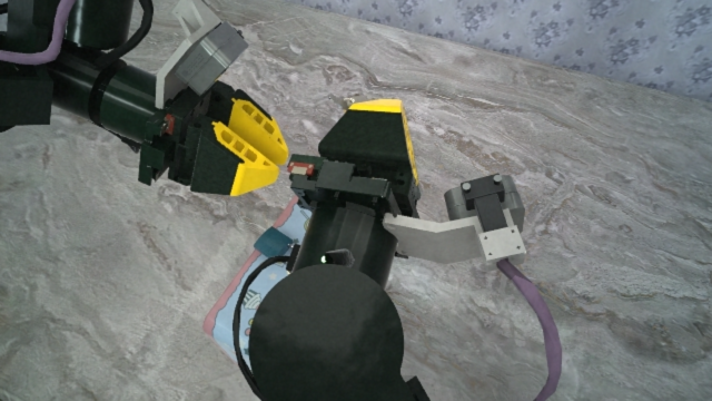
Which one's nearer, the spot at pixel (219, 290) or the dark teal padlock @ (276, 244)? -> dark teal padlock @ (276, 244)
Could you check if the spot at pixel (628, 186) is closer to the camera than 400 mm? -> no
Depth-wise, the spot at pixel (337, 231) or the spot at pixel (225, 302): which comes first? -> spot at pixel (337, 231)
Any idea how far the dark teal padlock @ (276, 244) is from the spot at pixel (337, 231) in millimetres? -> 150
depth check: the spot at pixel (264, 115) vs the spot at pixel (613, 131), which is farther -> spot at pixel (613, 131)
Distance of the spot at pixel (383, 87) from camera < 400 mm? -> no
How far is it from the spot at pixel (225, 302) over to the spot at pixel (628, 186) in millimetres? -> 522
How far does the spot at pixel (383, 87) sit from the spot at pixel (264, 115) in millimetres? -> 344
